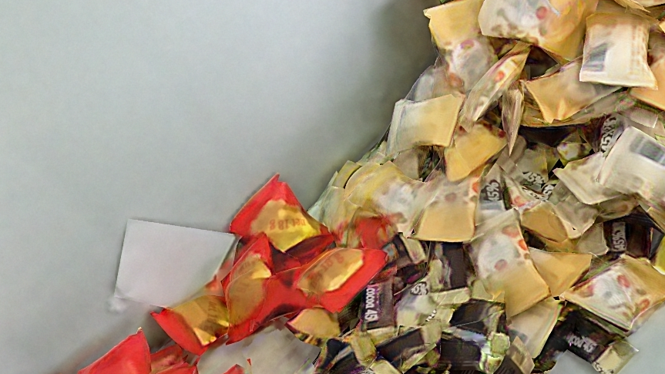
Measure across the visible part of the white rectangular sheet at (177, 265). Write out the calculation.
True size ≈ 6.4 cm
Edges: (171, 309), (183, 226)
Apparent size = √((183 - 171)² + (309 - 226)²) = 84 px
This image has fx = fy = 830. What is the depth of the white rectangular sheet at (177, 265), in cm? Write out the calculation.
Distance from the camera = focal length × true size / apparent size = 830 × 6.4 / 84 = 63.2 cm
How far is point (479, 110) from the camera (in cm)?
53.4
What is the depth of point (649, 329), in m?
0.482
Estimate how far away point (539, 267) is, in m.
0.509
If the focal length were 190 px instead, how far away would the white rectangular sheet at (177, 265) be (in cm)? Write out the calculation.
Distance from the camera = focal length × true size / apparent size = 190 × 6.4 / 84 = 14.5 cm
